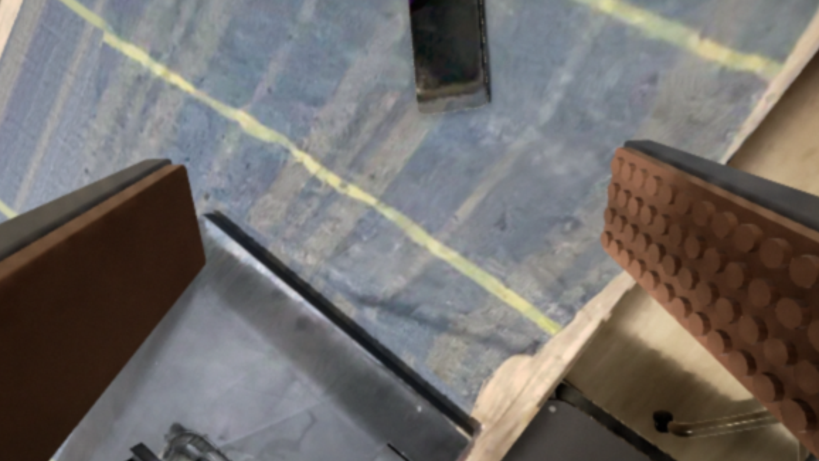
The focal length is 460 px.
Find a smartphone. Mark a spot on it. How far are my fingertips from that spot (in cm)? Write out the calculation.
Where the fingertips would meet: at (399, 185), depth ≈ 9.9 cm
Smartphone: at (444, 48), depth ≈ 49.7 cm
Forward = object depth - fingertip depth = 49.7 - 9.9 = 39.8 cm
Right of the fingertips ≈ 4.9 cm
Down from the fingertips ≈ -18.2 cm
Distance = sqrt(forward^2 + right^2 + down^2) = sqrt(39.8^2 + 4.9^2 + (-18.2)^2) = 44.0 cm
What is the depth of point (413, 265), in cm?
54.0
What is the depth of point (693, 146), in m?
0.455
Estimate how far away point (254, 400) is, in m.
0.555
